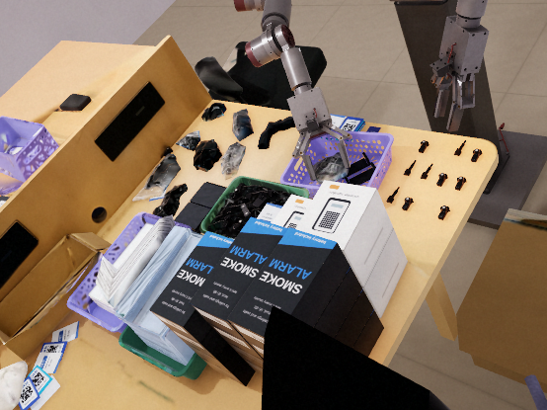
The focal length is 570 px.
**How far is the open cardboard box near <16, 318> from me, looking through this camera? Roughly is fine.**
About 1.5 metres.

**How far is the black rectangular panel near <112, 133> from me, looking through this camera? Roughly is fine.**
About 1.6 metres.

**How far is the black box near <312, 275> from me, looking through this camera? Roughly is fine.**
About 0.8 metres.

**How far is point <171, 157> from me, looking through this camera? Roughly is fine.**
About 1.7 metres.

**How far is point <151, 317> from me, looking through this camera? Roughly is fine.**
About 1.2 metres.

